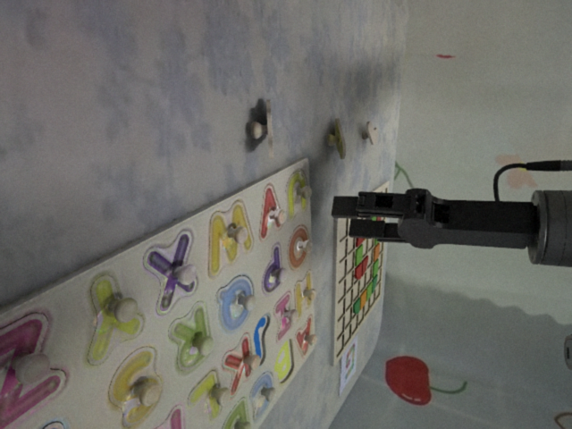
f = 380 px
1. Please compute the straight-line distance between the surface at (23, 385) and the alphabet peg puzzle board at (61, 345). Measure in inches. Answer in JSON.
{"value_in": 0.8}
2. What's the depth to the alphabet peg puzzle board at (61, 345)? Measure in inches. Answer in JSON.
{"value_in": 6.8}
3. I need the actual distance from the surface at (363, 7) to the surface at (150, 67), not the on-screen one. Measure in inches. Answer in JSON.
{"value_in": 13.3}
4. Depth reading at the surface at (23, 385)? Measure in inches. Answer in JSON.
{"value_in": 6.3}
